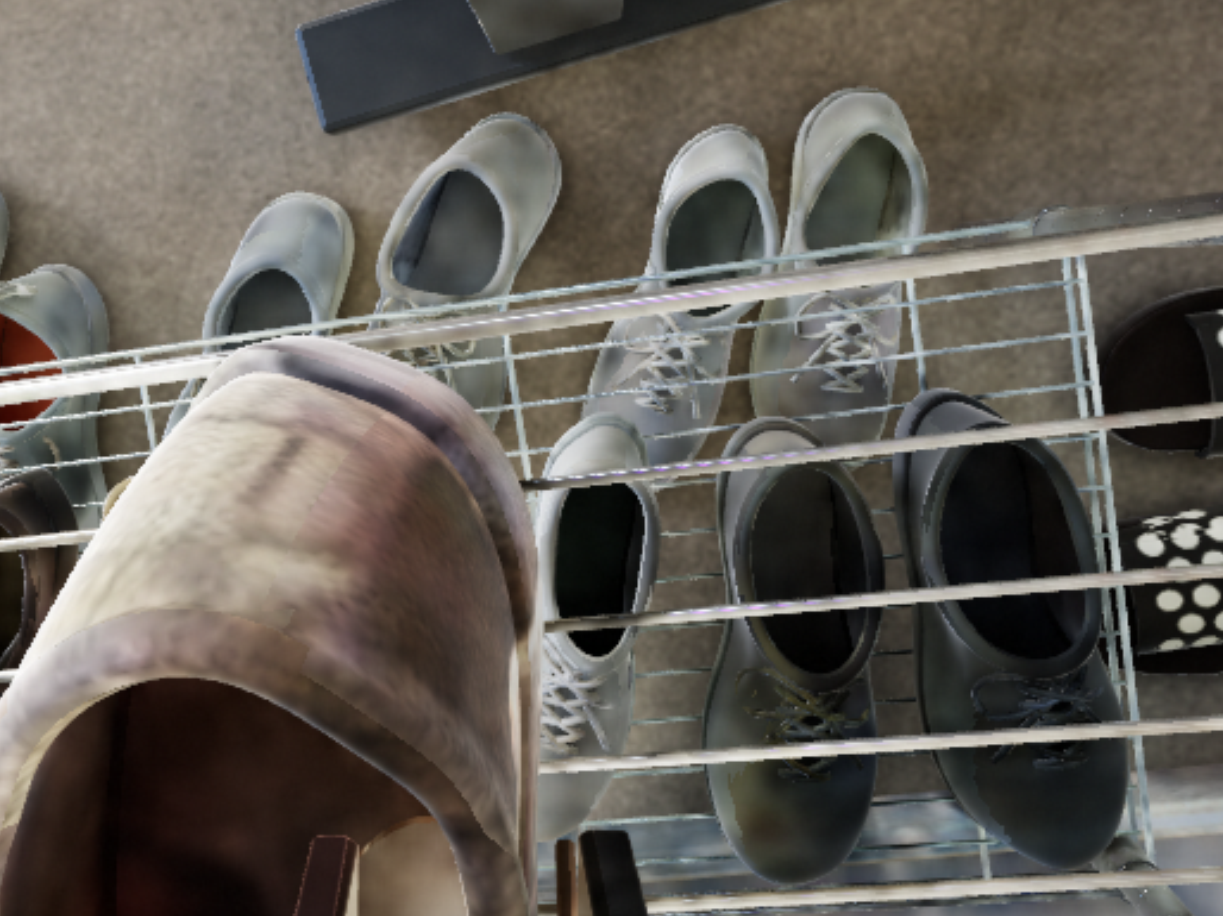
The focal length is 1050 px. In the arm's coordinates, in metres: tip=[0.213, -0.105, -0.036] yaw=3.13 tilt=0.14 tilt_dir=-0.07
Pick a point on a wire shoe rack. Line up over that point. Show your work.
Wire shoe rack: at (1143, 227)
Where the gripper would land: (483, 817)
Gap right in the image ≈ 0.118 m
Gap up in the image ≈ 0.104 m
Image right, in the arm's axes = (cos(yaw), sin(yaw)) = (cos(3.13), sin(3.13)) = (-1.000, 0.012)
Image up, in the arm's axes = (-sin(yaw), cos(yaw)) = (-0.012, -1.000)
Move = gap right × image right + gap up × image up = 0.118 × (-1.000, 0.012) + 0.104 × (-0.012, -1.000) = (-0.119, -0.103) m
Target = tip + move = (0.213, -0.105) + (-0.119, -0.103) = (0.094, -0.208) m
Length of the move = √((-0.119)² + (-0.103)²) = 0.157 m
Lined up to begin with (within 0.02 m)? 0.157 ≥ 0.02, so no
